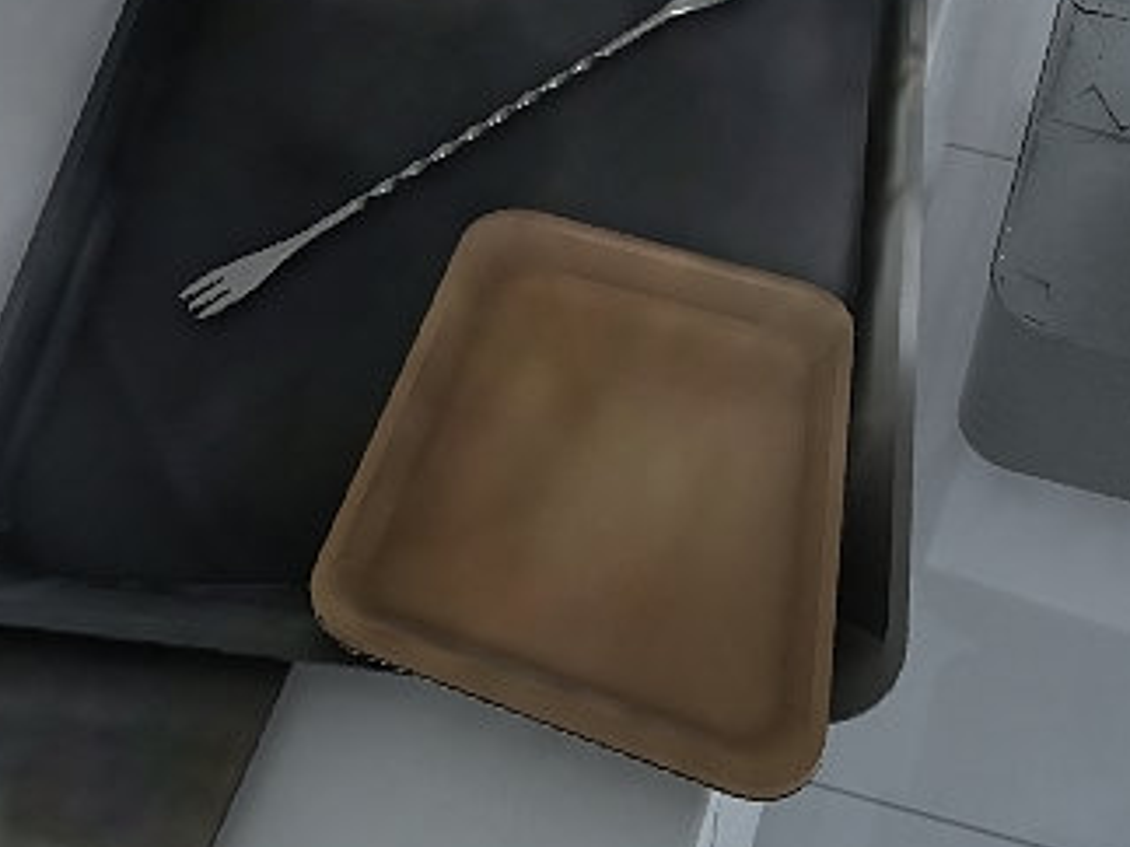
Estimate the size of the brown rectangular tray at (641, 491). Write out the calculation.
Actual span ≈ 15.8 cm
Opposite edges: (392, 395), (839, 566)
Span in the image = sqrt((839 - 392)^2 + (566 - 395)^2) = 479 px
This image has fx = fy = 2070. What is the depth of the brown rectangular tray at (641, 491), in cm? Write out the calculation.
Depth = focal length * actual span / span in the image = 2070 * 15.8 / 479 = 68.3 cm
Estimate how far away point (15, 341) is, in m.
0.71
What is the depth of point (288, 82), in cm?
80.2
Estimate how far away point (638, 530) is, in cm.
66.9
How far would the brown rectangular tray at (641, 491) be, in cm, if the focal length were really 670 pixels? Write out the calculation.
Depth = focal length * actual span / span in the image = 670 * 15.8 / 479 = 22.1 cm
